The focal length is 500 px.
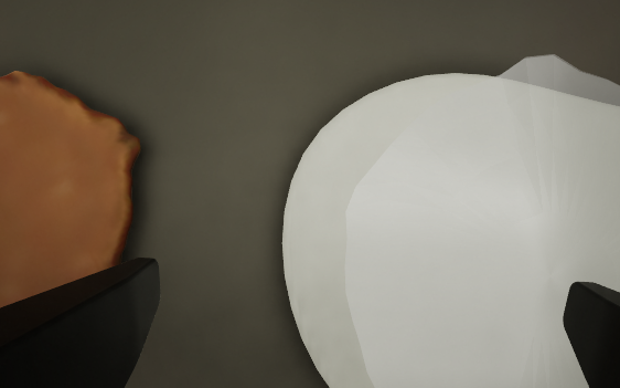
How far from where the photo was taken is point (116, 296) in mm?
86

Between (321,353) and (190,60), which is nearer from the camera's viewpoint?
(321,353)

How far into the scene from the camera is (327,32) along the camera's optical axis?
180mm

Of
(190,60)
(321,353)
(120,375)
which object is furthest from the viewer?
(190,60)

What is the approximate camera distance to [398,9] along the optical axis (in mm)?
180

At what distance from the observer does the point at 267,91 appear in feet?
0.59

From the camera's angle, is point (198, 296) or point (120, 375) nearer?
point (120, 375)

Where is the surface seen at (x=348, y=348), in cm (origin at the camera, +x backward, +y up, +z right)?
(-16.0, -5.0, 1.2)

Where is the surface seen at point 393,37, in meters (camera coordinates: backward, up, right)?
(-0.179, 0.056, 0.030)

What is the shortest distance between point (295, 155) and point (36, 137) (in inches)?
3.50

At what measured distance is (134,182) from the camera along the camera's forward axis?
0.18 m

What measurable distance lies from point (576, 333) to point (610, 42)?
122mm

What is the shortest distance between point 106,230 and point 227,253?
0.04 meters

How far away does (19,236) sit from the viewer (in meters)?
0.17

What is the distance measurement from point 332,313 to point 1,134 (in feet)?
0.42

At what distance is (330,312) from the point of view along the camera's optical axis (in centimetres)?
16.1

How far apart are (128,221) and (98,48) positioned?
0.07 metres

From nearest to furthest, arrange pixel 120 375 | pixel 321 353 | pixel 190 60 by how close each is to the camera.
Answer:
1. pixel 120 375
2. pixel 321 353
3. pixel 190 60

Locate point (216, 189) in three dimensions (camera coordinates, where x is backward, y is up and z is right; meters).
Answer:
(-0.177, 0.002, -0.033)

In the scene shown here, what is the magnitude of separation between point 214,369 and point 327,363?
4.1 centimetres

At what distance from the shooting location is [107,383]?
86 mm

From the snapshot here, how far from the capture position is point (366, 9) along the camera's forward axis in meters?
0.18

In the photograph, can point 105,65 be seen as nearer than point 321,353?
No
